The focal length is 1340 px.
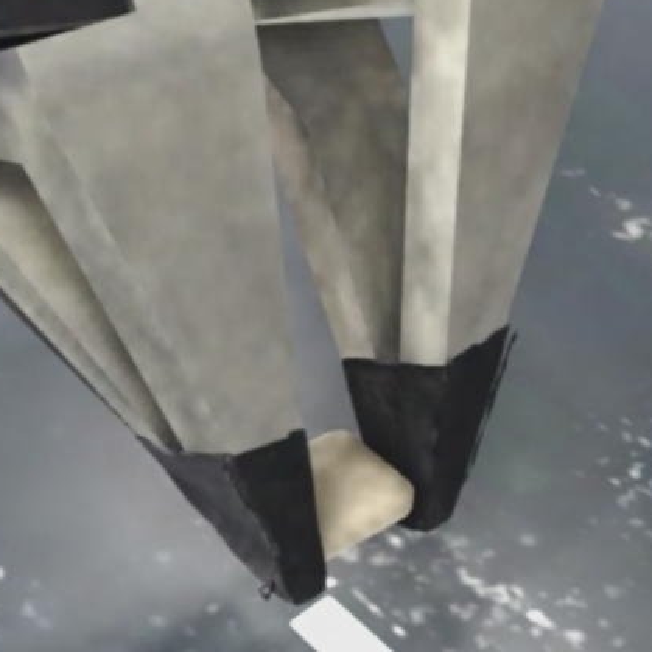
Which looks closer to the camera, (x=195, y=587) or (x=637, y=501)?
(x=195, y=587)

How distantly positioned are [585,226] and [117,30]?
19.4cm

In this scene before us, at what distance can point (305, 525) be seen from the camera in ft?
0.55

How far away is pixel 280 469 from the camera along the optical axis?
162mm

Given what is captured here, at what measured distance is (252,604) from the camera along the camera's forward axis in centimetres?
20.6

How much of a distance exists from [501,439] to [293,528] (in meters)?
0.08

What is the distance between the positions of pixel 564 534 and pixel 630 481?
20 mm

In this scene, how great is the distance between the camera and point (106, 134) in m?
0.13

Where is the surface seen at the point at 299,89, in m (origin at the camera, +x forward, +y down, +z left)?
(0.188, -0.032, 0.004)

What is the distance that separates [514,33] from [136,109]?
2.04 inches

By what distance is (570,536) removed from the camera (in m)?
0.22

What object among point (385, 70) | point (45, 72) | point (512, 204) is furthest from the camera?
point (385, 70)

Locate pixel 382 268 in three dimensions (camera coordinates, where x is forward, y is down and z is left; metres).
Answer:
(0.189, -0.008, -0.008)

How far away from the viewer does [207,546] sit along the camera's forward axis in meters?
0.22

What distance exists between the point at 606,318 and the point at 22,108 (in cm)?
17.2

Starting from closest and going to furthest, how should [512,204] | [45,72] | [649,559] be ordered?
[45,72], [512,204], [649,559]

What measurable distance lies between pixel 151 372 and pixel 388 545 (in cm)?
7.8

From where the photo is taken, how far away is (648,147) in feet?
1.11

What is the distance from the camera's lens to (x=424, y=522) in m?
0.19

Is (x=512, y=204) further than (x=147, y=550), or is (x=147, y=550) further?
(x=147, y=550)

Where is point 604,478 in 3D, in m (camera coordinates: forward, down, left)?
(0.235, 0.027, -0.050)

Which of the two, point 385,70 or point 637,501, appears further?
point 637,501

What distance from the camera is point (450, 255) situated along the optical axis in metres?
0.17
